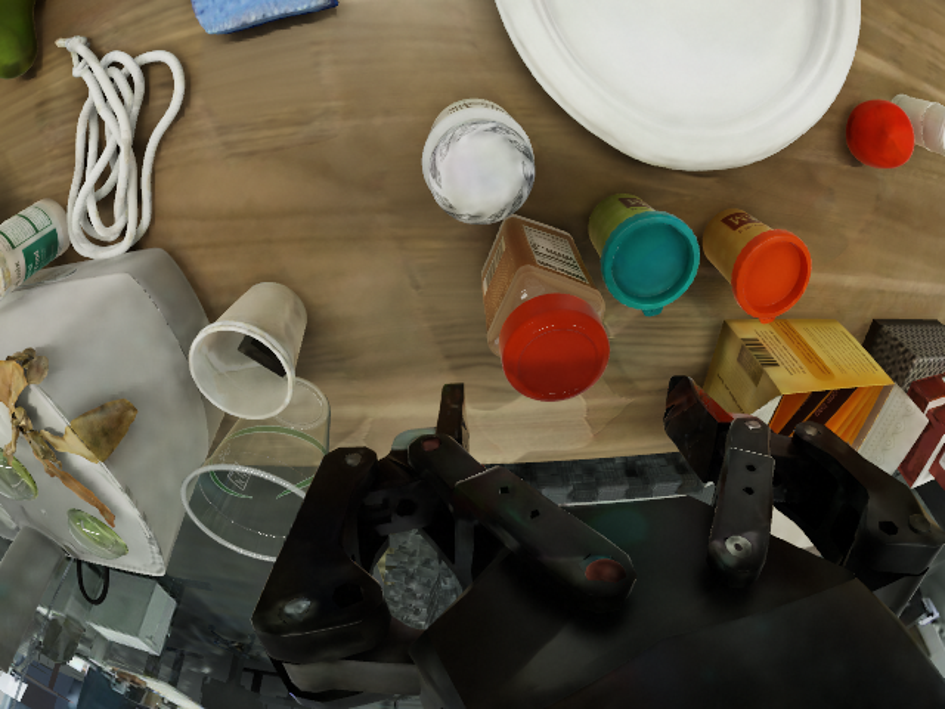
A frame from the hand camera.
how much to nudge the hand left or right for the red rounded toy at <880, 138>
I need it in centimetres. Answer: right 20.5
Which side would I find the white cup at <272, 392> on relative to my fingers, left or right? Answer: left
Give me the side offset to the point at <886, 201>, measured from the fingertips. I need it in centimetres. Answer: right 26.8
Lateral shift needed to align the end effector with the point at <898, 194> in centimetres? Answer: right 28.1
